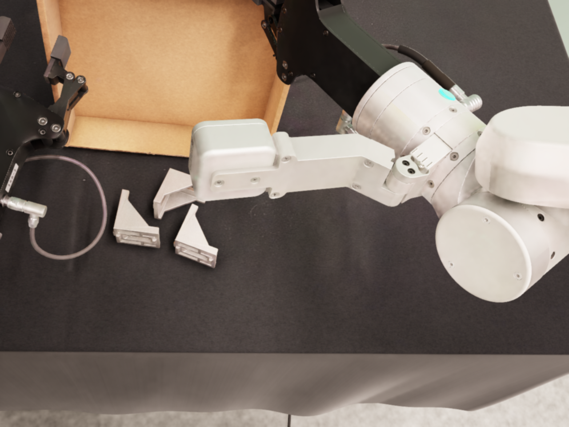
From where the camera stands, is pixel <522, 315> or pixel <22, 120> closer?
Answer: Closer: pixel <22, 120>
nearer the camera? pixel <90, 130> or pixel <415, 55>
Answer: Pixel <415, 55> is closest.
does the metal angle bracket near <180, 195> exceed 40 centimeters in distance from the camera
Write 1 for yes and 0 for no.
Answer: 1
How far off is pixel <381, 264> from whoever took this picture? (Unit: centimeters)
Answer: That's 55.6 centimeters.
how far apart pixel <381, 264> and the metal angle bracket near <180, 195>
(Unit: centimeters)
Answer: About 21.3 centimeters, straight-line.
